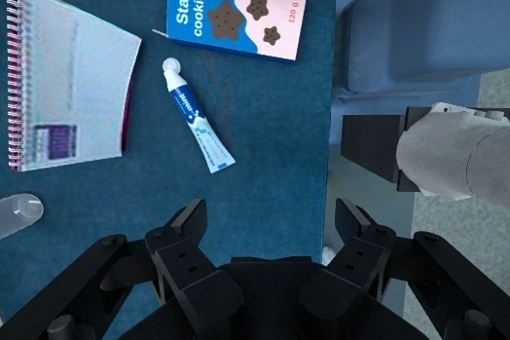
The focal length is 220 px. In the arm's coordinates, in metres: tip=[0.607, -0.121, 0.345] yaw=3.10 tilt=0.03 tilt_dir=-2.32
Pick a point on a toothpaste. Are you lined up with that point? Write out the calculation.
Toothpaste: pixel (175, 87)
Going straight down, the gripper lands at: (268, 147)
Offset right in the image ≈ -0.157 m
Offset up in the image ≈ 0.111 m
Image right, in the arm's axes = (cos(yaw), sin(yaw)) = (cos(3.10), sin(3.10)) = (-0.999, 0.042)
Image up, in the arm's axes = (-sin(yaw), cos(yaw)) = (-0.042, -0.999)
Move = offset right · image right + offset up · image up = -0.157 · (-0.999, 0.042) + 0.111 · (-0.042, -0.999) = (0.152, -0.117) m
Target = tip + move = (0.607, -0.121) + (0.152, -0.117) = (0.759, -0.238) m
Length of the move = √(0.152² + (-0.117)²) = 0.192 m
Lined up (within 0.02 m)? 0.192 ≥ 0.02, so no
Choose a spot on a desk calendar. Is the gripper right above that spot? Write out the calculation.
Desk calendar: pixel (58, 63)
Going straight down, the gripper lands at: (268, 147)
Offset right in the image ≈ -0.268 m
Offset up in the image ≈ 0.130 m
Image right, in the arm's axes = (cos(yaw), sin(yaw)) = (cos(3.10), sin(3.10)) = (-0.999, 0.042)
Image up, in the arm's axes = (-sin(yaw), cos(yaw)) = (-0.042, -0.999)
Move = offset right · image right + offset up · image up = -0.268 · (-0.999, 0.042) + 0.130 · (-0.042, -0.999) = (0.262, -0.141) m
Target = tip + move = (0.607, -0.121) + (0.262, -0.141) = (0.869, -0.262) m
Length of the move = √(0.262² + (-0.141)²) = 0.298 m
Lined up (within 0.02 m)? 0.298 ≥ 0.02, so no
